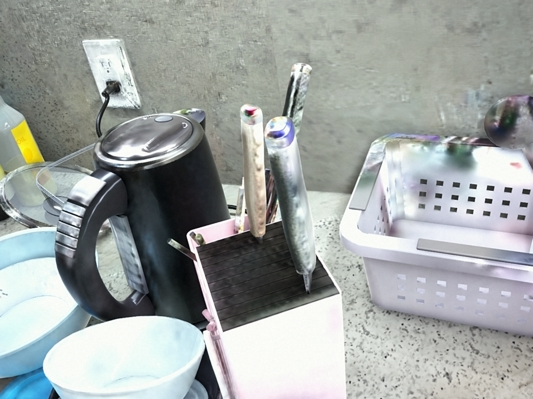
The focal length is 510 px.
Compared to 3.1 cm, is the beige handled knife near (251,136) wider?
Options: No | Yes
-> No
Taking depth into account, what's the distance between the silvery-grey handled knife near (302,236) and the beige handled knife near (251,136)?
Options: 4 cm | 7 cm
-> 7 cm
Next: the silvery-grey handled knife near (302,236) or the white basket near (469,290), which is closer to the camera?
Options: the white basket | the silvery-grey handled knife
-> the silvery-grey handled knife
